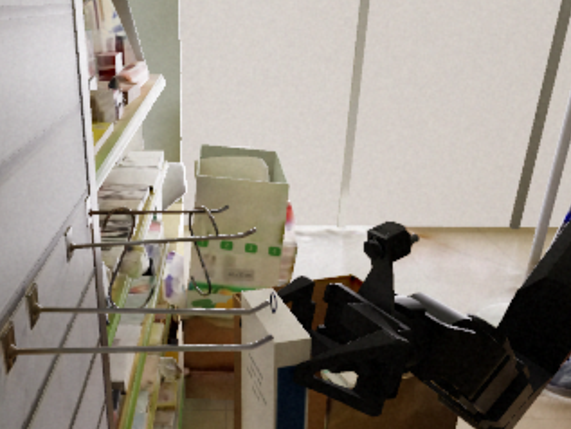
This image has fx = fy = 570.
* **farther from lens, the spot at pixel column 123, row 415 or the spot at pixel column 258, row 177:** the spot at pixel column 258, row 177
* **farther of the spot at pixel column 40, row 209 and the green edged shelf at column 126, row 411:** the green edged shelf at column 126, row 411
* **depth order the spot at pixel column 62, row 415 vs the spot at pixel column 384, row 424 - farther:** the spot at pixel column 384, row 424
* **the spot at pixel column 553, row 251-the spot at pixel column 38, row 350 closer to camera:** the spot at pixel column 38, row 350
* **range the green edged shelf at column 126, row 411 to the spot at pixel column 384, row 424:** 50 centimetres
